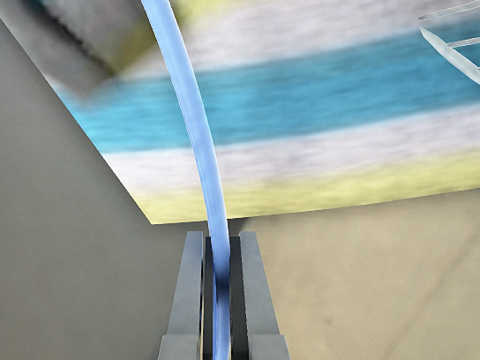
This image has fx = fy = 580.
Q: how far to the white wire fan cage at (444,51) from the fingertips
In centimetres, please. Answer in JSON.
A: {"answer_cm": 8}
